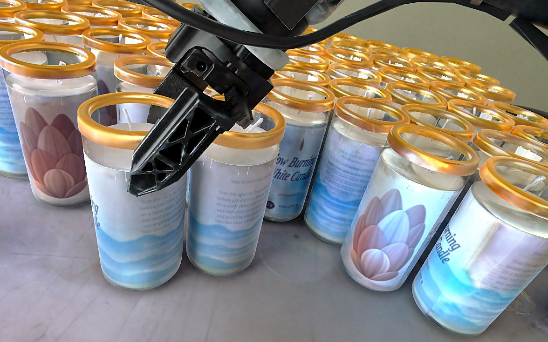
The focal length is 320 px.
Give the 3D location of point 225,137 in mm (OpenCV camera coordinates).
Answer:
(-31, -22, 206)

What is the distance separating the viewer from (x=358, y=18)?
13.9cm

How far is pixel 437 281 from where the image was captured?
27.6 centimetres

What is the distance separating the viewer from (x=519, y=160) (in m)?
0.255

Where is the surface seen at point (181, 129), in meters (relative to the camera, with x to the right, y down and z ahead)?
(-0.049, -0.022, 0.169)

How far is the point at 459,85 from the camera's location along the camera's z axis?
0.452m

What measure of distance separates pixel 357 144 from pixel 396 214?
6.9 centimetres

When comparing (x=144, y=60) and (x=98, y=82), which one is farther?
(x=98, y=82)

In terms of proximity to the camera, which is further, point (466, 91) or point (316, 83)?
point (466, 91)

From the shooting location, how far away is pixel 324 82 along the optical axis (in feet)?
1.177

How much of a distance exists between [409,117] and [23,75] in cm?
32.6

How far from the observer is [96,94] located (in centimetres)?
28.9

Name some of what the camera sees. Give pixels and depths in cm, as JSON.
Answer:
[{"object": "candle jar", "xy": [224, 244], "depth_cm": 26.1}]

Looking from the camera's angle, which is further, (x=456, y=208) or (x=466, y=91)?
(x=466, y=91)

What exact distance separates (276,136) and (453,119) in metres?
0.214

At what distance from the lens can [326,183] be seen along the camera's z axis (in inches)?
12.66

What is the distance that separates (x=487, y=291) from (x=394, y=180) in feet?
0.355

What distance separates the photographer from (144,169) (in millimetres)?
178
